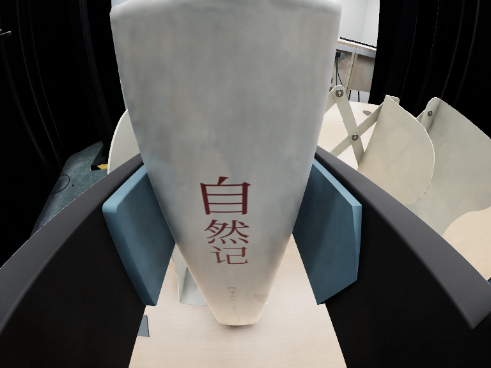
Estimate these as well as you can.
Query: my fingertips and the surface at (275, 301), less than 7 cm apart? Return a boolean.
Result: false
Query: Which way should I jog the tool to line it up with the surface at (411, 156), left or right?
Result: right
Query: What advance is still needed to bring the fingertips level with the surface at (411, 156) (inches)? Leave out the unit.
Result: 3.1
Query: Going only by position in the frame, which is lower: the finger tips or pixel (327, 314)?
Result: pixel (327, 314)
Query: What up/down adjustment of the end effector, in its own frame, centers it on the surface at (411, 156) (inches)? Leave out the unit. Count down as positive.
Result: 0.4
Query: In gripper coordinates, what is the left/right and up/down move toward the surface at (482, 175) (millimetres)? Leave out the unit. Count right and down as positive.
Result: (255, 13)
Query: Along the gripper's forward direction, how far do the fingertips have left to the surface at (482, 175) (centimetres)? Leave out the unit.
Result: 3.9
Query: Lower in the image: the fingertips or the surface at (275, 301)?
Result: the surface at (275, 301)
